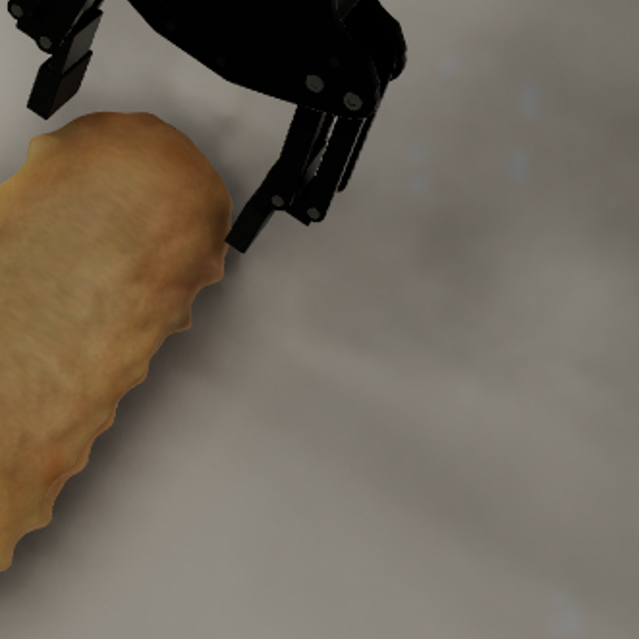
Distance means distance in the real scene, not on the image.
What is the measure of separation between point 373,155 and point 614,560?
0.153 m

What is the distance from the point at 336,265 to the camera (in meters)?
0.373

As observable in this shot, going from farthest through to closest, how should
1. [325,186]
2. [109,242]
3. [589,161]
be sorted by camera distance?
1. [589,161]
2. [109,242]
3. [325,186]

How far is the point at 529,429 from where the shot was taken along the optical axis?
1.229 feet

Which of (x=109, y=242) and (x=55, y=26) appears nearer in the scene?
(x=55, y=26)

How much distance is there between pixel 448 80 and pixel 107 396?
156 millimetres

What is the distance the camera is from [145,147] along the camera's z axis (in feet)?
1.105

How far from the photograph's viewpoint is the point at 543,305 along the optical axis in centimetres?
38.1

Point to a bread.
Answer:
(103,294)

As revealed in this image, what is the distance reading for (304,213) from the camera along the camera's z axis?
312mm

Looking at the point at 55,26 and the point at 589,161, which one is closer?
the point at 55,26

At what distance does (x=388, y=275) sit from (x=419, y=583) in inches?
3.87

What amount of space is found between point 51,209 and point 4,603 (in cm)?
11.7

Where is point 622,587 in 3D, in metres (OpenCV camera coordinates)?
(0.098, 0.086, 0.372)

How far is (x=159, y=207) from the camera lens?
1.097 feet

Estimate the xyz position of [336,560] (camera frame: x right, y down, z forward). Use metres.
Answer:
(0.005, 0.075, 0.361)

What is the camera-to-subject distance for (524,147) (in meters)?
0.387

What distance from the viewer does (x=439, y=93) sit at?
0.385 m
